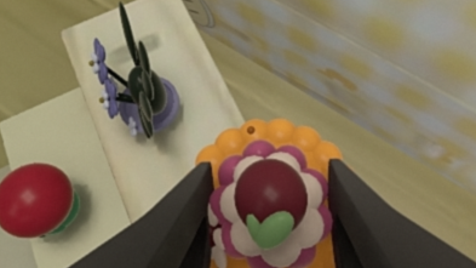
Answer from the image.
Estimate the left/right move needed to align the gripper with the red headed figurine at (49,207). Answer in cm. A rough figure will do. Don't use digits. Ten centimetres left
How far is it, along the gripper's heading, from the fingertips to the red headed figurine at (49,207) in cm? A rough figure will do. Don't use digits. Six centimetres
How far is the red headed figurine at (49,207) displaced vertically from the end effector's aim, in the end effector frame in cm? A rough figure will do. Don't use digits. Seven centimetres down
